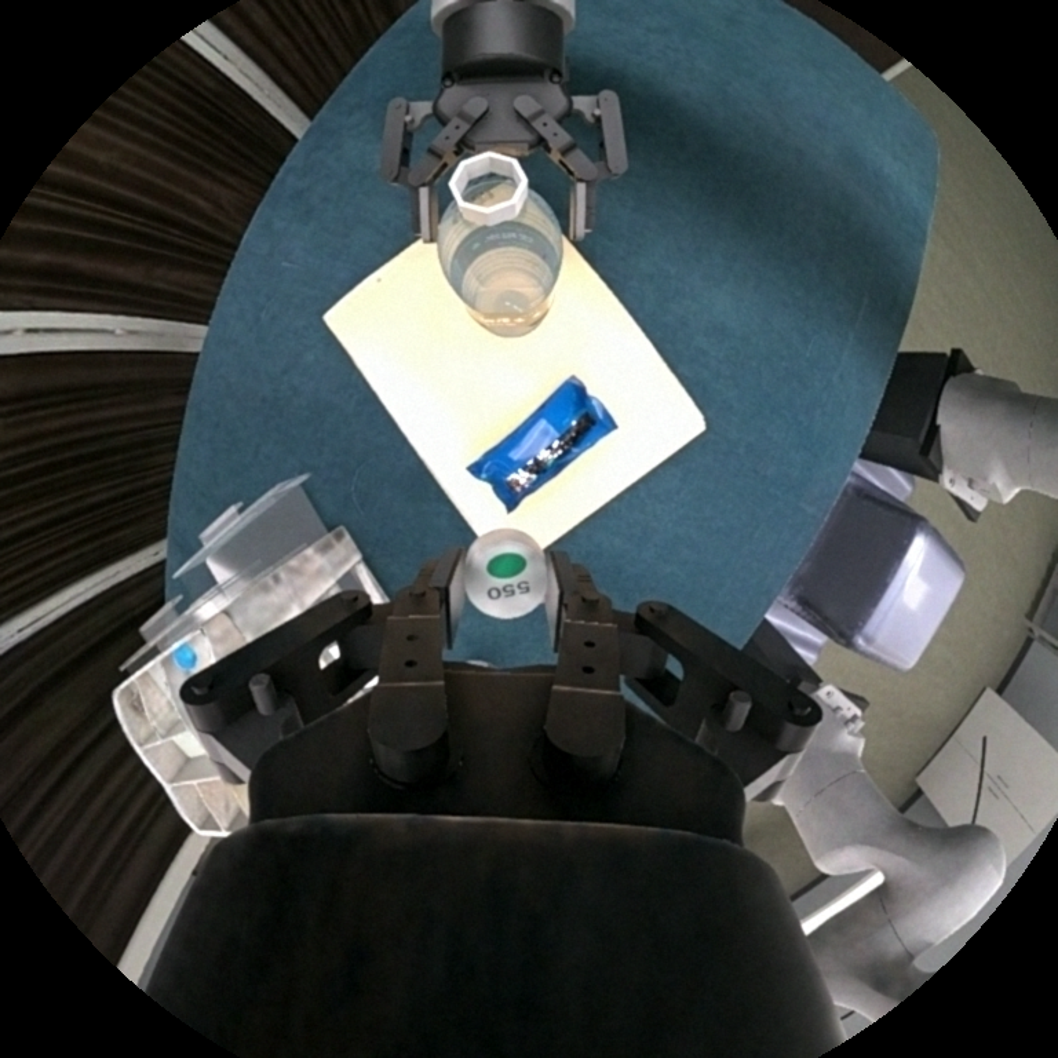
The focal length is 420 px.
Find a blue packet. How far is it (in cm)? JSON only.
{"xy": [550, 433], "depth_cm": 32.8}
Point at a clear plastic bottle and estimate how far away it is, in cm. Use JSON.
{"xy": [517, 233], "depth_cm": 13.6}
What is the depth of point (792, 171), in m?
0.26
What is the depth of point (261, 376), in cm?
33.4
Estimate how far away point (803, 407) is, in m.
0.34
